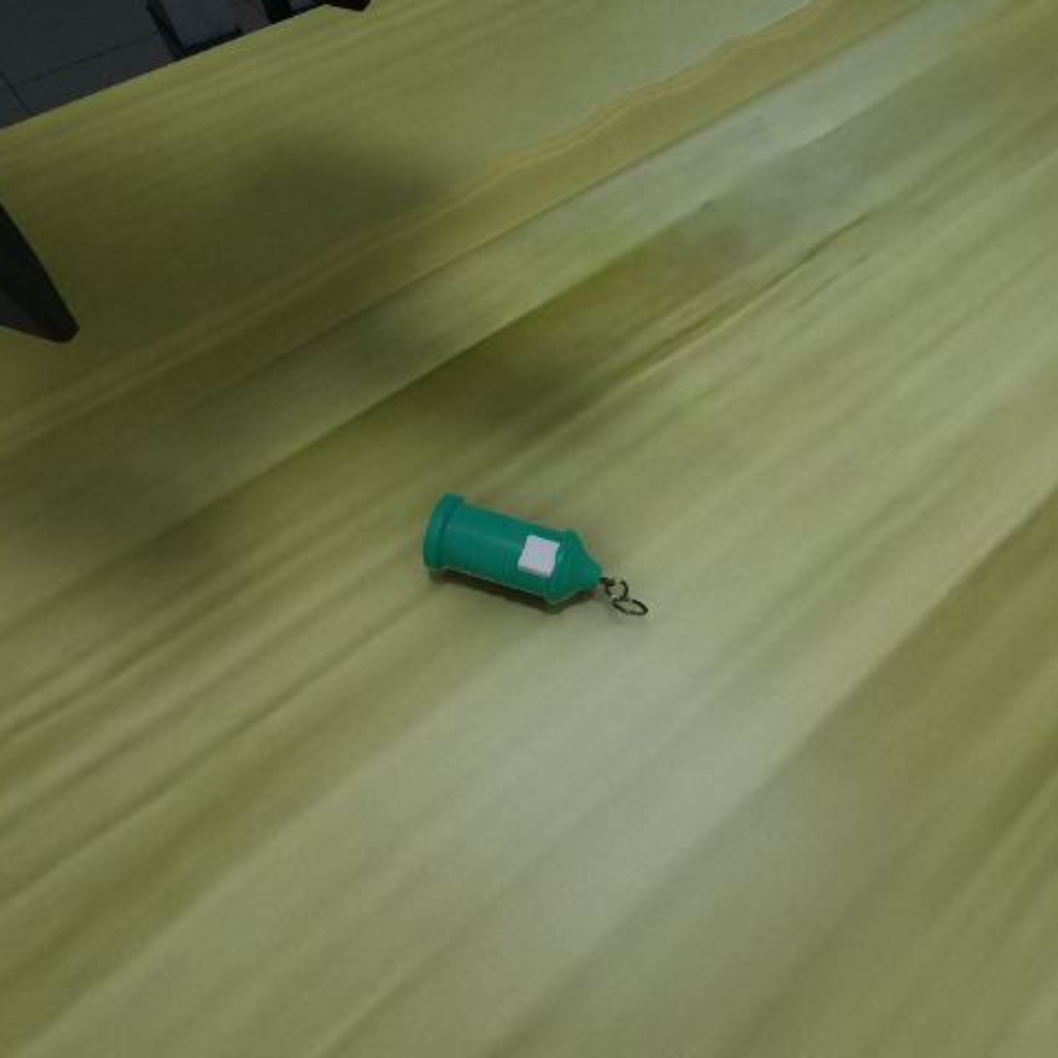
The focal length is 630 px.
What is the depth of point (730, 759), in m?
0.137
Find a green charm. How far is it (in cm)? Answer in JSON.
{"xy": [477, 554], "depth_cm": 13.9}
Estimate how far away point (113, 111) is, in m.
0.233
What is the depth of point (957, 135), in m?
0.231
